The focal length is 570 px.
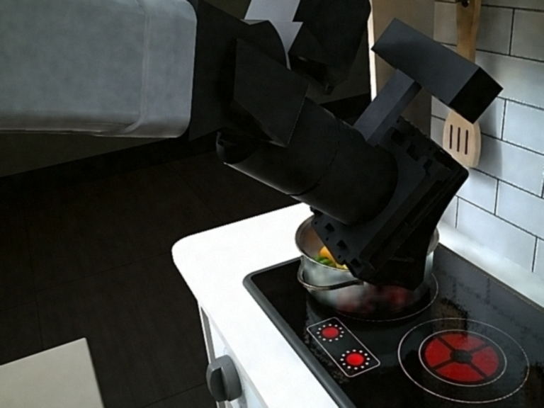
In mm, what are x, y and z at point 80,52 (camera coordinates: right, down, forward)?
(-67, -53, 197)

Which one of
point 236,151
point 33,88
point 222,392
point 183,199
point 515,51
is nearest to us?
point 33,88

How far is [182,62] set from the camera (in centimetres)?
22.4

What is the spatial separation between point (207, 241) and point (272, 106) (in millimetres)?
373

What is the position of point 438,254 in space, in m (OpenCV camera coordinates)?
(0.160, 0.049, 0.545)

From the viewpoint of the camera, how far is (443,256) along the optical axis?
0.542 m

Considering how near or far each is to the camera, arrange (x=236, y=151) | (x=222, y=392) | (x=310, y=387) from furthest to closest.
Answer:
1. (x=222, y=392)
2. (x=310, y=387)
3. (x=236, y=151)

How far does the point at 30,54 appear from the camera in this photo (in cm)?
18.5

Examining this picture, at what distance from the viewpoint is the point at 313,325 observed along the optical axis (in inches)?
18.37

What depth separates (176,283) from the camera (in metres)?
1.578

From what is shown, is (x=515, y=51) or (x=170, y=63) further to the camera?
(x=515, y=51)

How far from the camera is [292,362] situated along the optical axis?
1.425 feet

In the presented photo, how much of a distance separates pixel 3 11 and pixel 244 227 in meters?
0.478

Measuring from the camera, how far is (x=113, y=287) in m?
1.590

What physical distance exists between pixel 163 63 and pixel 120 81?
1.9 cm

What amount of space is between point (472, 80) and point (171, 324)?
1.221 metres

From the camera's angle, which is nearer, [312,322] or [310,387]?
[310,387]

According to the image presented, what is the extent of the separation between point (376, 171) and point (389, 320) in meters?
0.166

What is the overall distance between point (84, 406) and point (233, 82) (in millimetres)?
466

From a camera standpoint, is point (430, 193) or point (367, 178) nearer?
point (367, 178)

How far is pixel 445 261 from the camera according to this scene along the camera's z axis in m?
0.534

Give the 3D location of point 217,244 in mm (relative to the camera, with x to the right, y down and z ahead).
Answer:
(-59, 43, 614)

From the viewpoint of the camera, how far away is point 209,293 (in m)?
0.529
